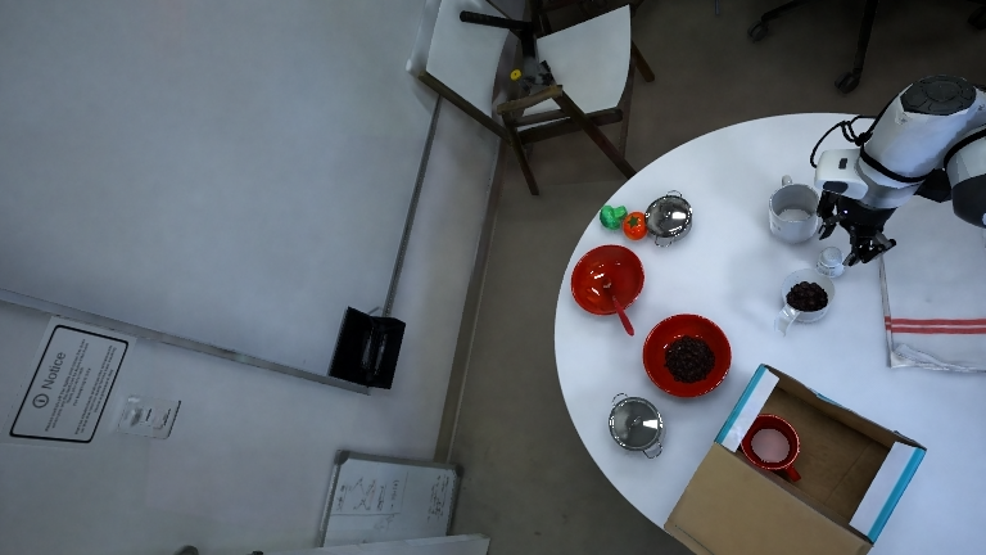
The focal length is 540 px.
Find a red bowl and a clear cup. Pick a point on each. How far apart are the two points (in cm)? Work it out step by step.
Red bowl: at (654, 341), depth ≈ 109.1 cm
Clear cup: at (783, 323), depth ≈ 97.6 cm
Difference in the image plane ≈ 20.5 cm
Depth difference = 109.1 - 97.6 = 11.5 cm
Straight-line distance = sqrt(difference in the image plane^2 + depth difference^2) = sqrt(20.5^2 + 11.5^2) = 23.5 cm
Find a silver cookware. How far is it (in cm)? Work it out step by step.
Position in the image: (672, 216)
Edge pixels: (644, 216), (691, 216)
Size in pixels = 691 - 644 = 47 px
Real size ≈ 9.8 cm
Depth = focal length * real size / size in pixels = 540 * 9.8 / 47 = 112.6 cm
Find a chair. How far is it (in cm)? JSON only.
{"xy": [605, 55], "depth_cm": 189.7}
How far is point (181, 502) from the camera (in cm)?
116.6
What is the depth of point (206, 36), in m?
1.192
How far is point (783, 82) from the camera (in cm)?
197.4
